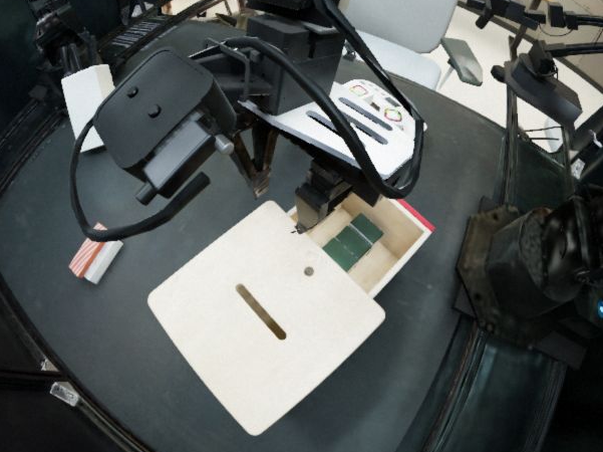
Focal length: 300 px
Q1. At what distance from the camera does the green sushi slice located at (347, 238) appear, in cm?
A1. 33.1 cm

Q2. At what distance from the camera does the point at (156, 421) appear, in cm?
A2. 27.8 cm

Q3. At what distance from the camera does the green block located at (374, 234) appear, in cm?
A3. 33.2 cm

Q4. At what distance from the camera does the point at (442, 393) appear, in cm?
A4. 30.1 cm

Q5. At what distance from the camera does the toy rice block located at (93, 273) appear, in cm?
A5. 33.4 cm

